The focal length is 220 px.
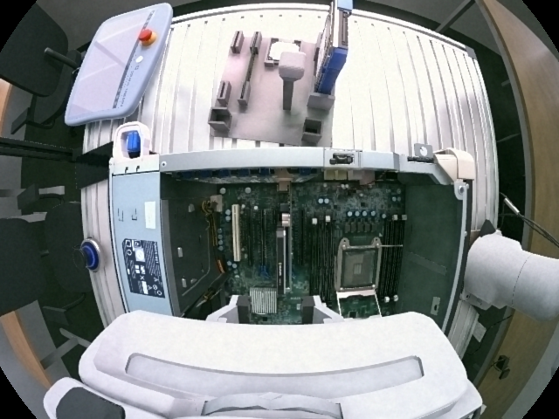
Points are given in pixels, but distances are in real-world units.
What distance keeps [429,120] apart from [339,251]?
31.8 cm

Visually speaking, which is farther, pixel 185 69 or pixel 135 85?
pixel 185 69

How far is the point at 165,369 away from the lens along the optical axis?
2.96 inches

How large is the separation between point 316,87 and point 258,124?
0.370ft

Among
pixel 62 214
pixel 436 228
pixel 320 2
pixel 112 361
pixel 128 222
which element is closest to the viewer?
pixel 112 361

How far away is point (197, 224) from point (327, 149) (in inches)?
7.48

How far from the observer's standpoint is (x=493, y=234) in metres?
0.332

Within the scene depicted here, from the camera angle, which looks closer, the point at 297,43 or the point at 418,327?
the point at 418,327

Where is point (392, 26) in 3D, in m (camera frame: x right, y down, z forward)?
(0.255, -0.412, 0.330)

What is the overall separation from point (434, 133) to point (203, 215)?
1.471 ft

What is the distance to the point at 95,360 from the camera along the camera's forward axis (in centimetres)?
5.9

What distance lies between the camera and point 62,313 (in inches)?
22.21

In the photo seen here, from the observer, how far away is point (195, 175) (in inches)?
8.81

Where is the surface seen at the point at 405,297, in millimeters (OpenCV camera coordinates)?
(221, 154, 323)

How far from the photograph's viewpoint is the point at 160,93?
35.4cm

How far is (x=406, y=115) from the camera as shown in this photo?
354 mm

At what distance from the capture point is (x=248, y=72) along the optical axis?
0.316 metres
